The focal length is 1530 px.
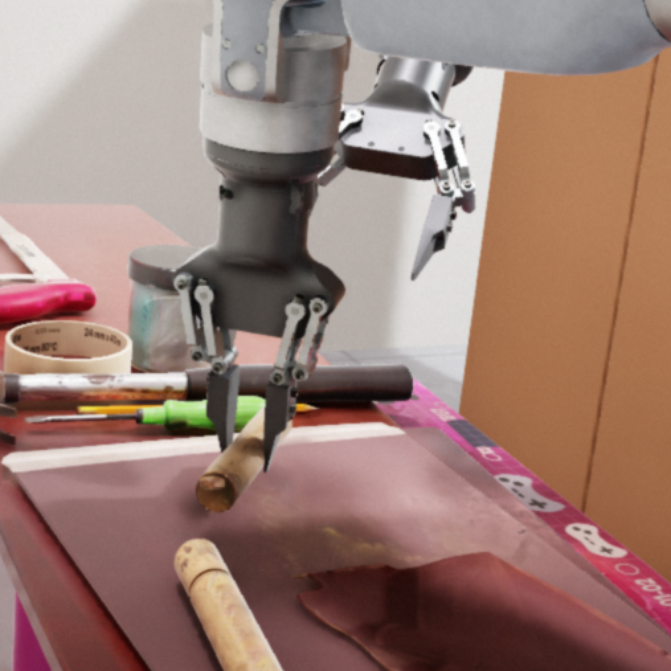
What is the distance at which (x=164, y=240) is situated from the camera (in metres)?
1.492

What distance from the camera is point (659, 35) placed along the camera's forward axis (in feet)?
1.946

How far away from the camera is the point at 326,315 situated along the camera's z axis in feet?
2.721

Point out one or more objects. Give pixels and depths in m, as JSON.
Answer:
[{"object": "light wooden dowel", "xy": [207, 580], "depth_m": 0.743}, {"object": "thin flat sheet", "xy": [494, 646], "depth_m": 0.753}, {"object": "red handled hacksaw", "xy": [45, 297], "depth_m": 1.186}, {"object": "green screwdriver", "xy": [191, 418], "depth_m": 0.997}]

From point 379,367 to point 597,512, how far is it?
127.9 cm

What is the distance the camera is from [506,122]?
2473mm

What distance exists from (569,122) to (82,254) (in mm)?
1114

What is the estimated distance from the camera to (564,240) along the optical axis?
2340 mm

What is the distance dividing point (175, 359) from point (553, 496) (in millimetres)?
288

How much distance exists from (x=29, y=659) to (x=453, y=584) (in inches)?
16.02

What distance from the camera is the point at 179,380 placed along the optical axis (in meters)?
1.041

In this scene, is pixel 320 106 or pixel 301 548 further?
pixel 301 548

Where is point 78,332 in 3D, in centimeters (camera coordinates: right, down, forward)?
(-18.8, -0.2, 111.8)

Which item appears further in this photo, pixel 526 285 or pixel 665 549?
pixel 526 285

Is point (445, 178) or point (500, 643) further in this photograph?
point (445, 178)

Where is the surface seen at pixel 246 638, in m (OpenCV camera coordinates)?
(-0.040, 0.136, 0.691)

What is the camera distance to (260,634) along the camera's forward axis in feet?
2.294

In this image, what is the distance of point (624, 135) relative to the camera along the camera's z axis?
2.194 metres
